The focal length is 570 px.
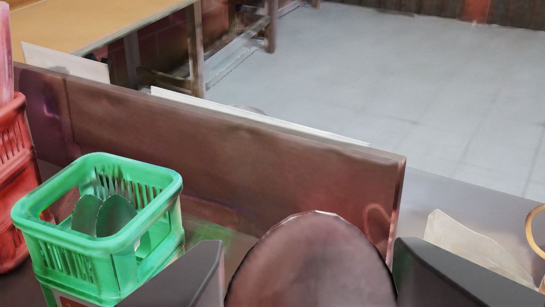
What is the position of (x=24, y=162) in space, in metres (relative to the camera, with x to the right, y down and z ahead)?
(-0.261, 0.010, 0.600)

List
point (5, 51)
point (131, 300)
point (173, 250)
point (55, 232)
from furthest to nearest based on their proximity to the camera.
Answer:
1. point (5, 51)
2. point (173, 250)
3. point (55, 232)
4. point (131, 300)

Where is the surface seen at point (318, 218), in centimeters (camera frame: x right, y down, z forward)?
(0.8, 1.1, 10.1)

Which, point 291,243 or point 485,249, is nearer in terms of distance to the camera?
point 291,243

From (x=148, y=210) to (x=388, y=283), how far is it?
0.329 meters

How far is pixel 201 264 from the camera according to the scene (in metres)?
0.093

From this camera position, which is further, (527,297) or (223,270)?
(223,270)

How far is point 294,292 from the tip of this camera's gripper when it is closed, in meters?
0.006

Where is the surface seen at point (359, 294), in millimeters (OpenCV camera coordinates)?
(17, 27, 111)

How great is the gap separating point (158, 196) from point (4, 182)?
233 mm

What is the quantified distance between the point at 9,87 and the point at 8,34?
0.052 meters

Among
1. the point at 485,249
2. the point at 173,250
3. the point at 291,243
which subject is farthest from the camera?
the point at 485,249

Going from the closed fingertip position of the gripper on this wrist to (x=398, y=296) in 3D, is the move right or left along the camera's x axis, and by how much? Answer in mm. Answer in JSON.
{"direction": "right", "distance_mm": 19}

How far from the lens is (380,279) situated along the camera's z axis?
10.7 cm

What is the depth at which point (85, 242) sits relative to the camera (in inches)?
15.26

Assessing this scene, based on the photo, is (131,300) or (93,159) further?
(93,159)

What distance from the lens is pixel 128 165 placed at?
47.6 centimetres

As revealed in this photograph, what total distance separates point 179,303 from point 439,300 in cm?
4.0

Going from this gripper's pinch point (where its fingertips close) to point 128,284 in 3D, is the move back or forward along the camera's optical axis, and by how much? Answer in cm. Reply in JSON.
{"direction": "forward", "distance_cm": 30.7}

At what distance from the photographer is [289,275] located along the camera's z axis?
0.110 m

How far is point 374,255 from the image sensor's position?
4.09 inches

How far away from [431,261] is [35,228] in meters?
0.369

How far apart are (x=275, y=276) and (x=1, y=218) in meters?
0.543

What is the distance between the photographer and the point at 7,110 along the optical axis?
0.560 meters

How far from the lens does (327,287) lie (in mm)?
112

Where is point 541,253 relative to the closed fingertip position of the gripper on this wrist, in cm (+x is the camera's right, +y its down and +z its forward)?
(18.5, 4.9, 29.1)

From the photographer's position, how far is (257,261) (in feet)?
0.343
